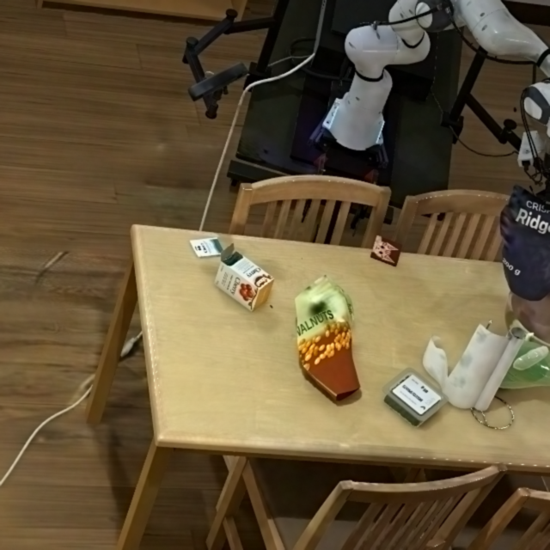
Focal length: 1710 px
will need to grip the tea box seen at (245, 291), how wide is it
Give it in m. A rough figure will do. Format: JSON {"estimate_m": 0.1}
How far from the camera would you say the chair seen at (416, 203) is, in m? A rough figure will do. Format: JSON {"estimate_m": 4.9}
The clear plastic container less wide than 0.06 metres? Format: JSON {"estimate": false}
